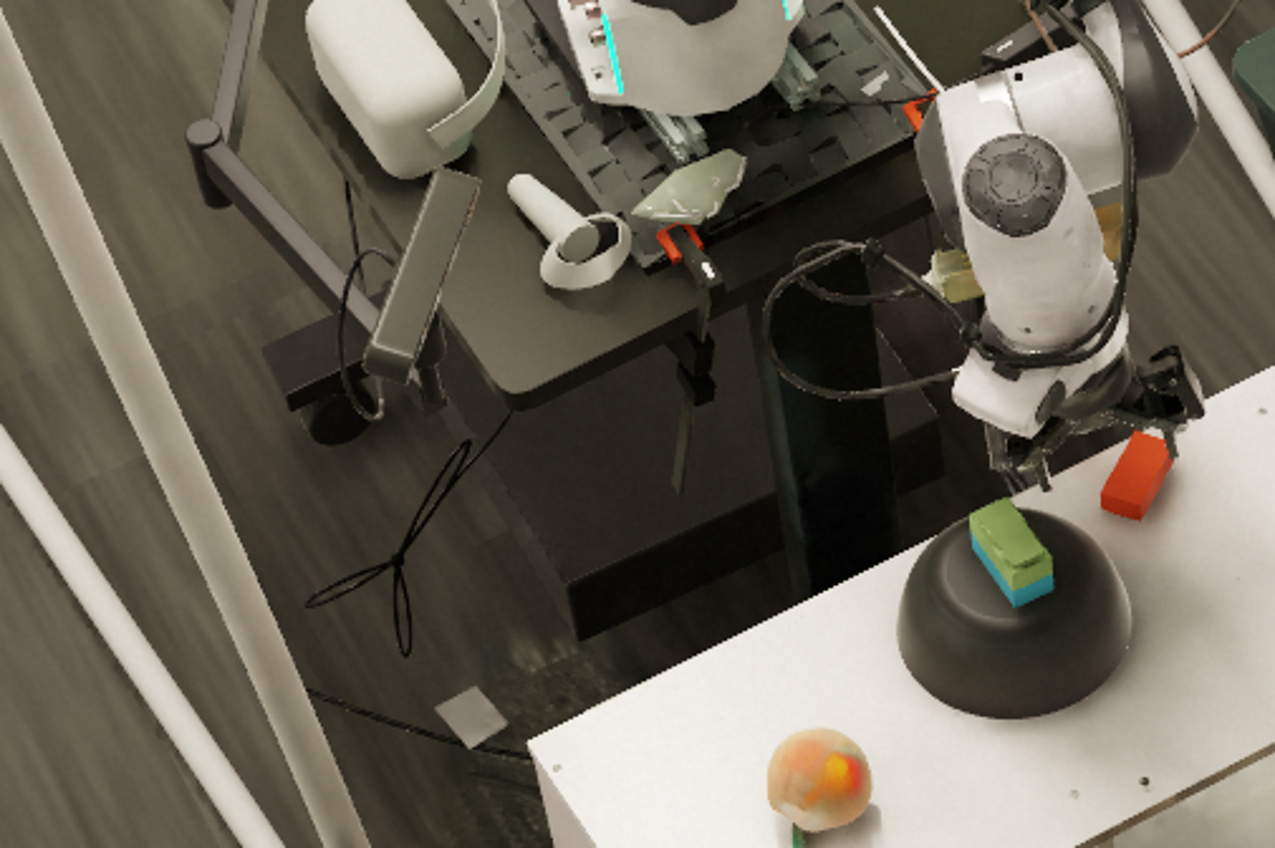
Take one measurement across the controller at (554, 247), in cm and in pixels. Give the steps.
Real span ≈ 5.9 cm
Edge pixels: (541, 274), (573, 209)
Apparent span = sqrt((573 - 541)^2 + (274 - 209)^2) = 72 px
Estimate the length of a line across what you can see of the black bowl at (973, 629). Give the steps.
Real span ≈ 16.7 cm
Edge pixels: (899, 613), (1131, 613)
Apparent span = 1131 - 899 = 232 px
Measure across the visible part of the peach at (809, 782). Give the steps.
Real span ≈ 7.3 cm
Edge pixels: (777, 744), (845, 823)
Apparent span = sqrt((845 - 777)^2 + (823 - 744)^2) = 104 px
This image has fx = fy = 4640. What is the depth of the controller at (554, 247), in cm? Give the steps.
Distance from the camera = focal length * real span / apparent span = 4640 * 5.9 / 72 = 380.2 cm
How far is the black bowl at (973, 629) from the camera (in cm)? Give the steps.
Distance from the camera = focal length * real span / apparent span = 4640 * 16.7 / 232 = 334.0 cm
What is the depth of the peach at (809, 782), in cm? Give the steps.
Distance from the camera = focal length * real span / apparent span = 4640 * 7.3 / 104 = 325.7 cm
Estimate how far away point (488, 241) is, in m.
3.644
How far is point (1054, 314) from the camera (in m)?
3.041
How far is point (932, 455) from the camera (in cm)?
437.9
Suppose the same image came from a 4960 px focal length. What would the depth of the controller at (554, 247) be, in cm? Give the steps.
Distance from the camera = focal length * real span / apparent span = 4960 * 5.9 / 72 = 406.4 cm
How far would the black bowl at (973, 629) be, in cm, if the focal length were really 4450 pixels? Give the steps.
Distance from the camera = focal length * real span / apparent span = 4450 * 16.7 / 232 = 320.3 cm
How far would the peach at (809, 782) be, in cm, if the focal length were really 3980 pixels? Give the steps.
Distance from the camera = focal length * real span / apparent span = 3980 * 7.3 / 104 = 279.4 cm
